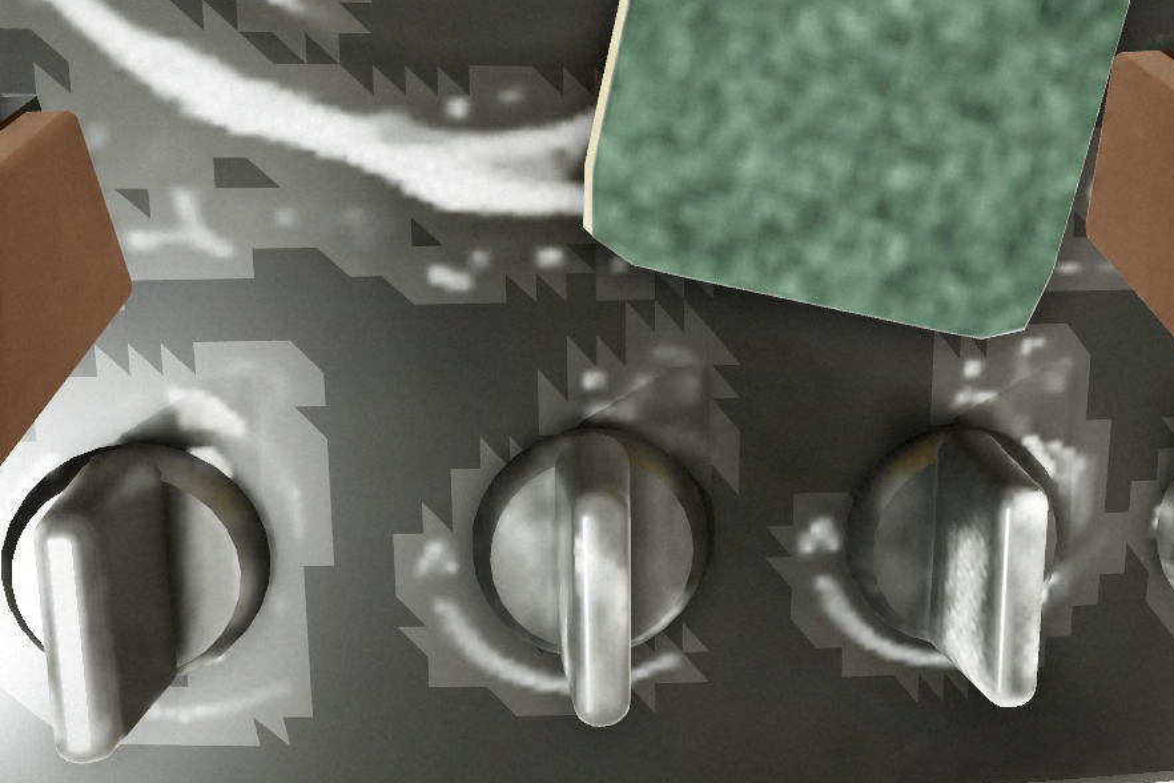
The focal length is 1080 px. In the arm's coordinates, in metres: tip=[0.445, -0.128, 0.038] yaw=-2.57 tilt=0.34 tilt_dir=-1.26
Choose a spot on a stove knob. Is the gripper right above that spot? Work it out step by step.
Stove knob: pixel (133, 520)
Going straight down, the gripper lands at: (565, 128)
Offset right in the picture ≈ -0.070 m
Offset up in the picture ≈ -0.054 m
Picture right, in the arm's axes = (cos(yaw), sin(yaw)) = (cos(-2.57), sin(-2.57)) = (-0.841, -0.541)
Picture up, in the arm's axes = (-sin(yaw), cos(yaw)) = (0.541, -0.841)
Move = offset right · picture right + offset up · picture up = -0.070 · (-0.841, -0.541) + (-0.054) · (0.541, -0.841) = (0.030, 0.083) m
Target = tip + move = (0.445, -0.128) + (0.030, 0.083) = (0.475, -0.045) m
Distance to move = √(0.030² + 0.083²) = 0.088 m
Lined up (within 0.02 m)? 0.088 ≥ 0.02, so no
